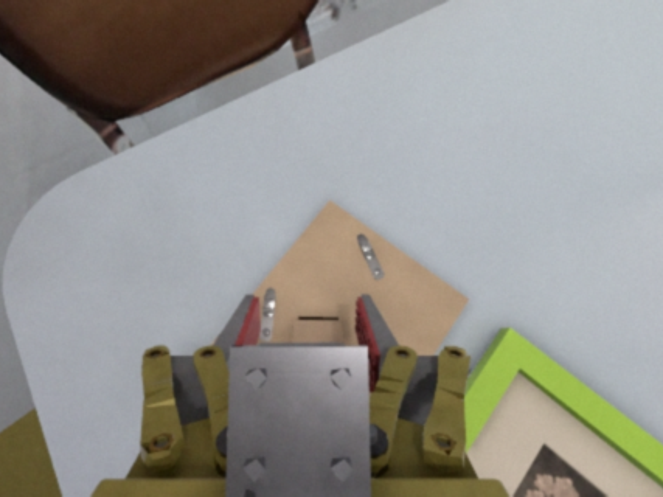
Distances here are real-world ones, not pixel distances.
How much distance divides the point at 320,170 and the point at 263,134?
0.192ft

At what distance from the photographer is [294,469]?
0.06 metres

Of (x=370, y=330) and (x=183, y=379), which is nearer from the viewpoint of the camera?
(x=183, y=379)

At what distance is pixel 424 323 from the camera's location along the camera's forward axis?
25.0 centimetres

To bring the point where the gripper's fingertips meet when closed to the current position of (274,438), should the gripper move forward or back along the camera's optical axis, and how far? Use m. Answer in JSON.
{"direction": "back", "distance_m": 0.131}

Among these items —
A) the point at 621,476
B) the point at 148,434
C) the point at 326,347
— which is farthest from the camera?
the point at 621,476

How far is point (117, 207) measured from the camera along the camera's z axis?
259 mm

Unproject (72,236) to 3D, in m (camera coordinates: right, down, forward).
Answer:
(-0.199, -0.009, 0.250)

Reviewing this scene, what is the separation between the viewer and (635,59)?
33.4 cm

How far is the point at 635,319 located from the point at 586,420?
3.63 inches

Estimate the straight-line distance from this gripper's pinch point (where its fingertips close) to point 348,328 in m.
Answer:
0.06

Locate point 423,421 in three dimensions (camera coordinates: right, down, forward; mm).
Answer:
(35, 66, 133)

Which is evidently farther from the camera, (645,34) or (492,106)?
(645,34)

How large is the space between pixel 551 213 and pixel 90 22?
0.47 meters

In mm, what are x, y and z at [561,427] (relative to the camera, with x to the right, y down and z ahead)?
(149, 117, 231)

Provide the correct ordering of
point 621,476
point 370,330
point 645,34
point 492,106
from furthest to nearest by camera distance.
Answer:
point 645,34, point 492,106, point 621,476, point 370,330

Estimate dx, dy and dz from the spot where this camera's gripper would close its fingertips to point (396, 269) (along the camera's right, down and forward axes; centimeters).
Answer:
(6.2, -2.1, 6.4)

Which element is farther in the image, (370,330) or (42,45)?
(42,45)

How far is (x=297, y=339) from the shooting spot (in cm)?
23.7

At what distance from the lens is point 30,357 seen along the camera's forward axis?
22.5 cm

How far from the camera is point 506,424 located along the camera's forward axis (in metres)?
0.23

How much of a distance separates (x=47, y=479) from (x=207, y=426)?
2.434 feet

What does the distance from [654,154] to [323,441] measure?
0.39 m

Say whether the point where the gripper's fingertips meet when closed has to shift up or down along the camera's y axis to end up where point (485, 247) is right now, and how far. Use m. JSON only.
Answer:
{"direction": "up", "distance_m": 0.037}

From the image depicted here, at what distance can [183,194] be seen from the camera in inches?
10.47

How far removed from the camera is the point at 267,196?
0.27 m

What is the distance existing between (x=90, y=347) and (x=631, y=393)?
0.38m
